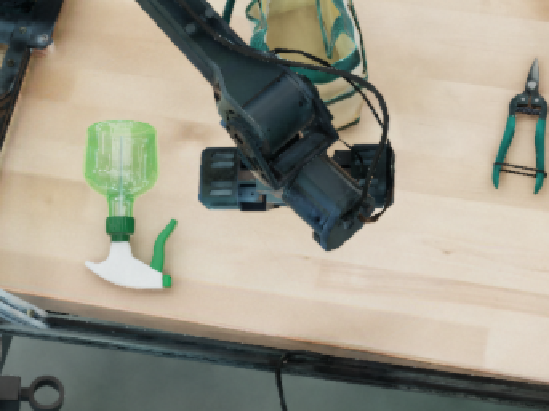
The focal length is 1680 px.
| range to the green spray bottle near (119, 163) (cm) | 171 |
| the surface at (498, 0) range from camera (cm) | 187 |
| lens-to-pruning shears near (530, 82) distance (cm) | 181 |
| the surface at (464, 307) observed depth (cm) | 170 |
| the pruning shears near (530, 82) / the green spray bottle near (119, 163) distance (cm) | 45 |
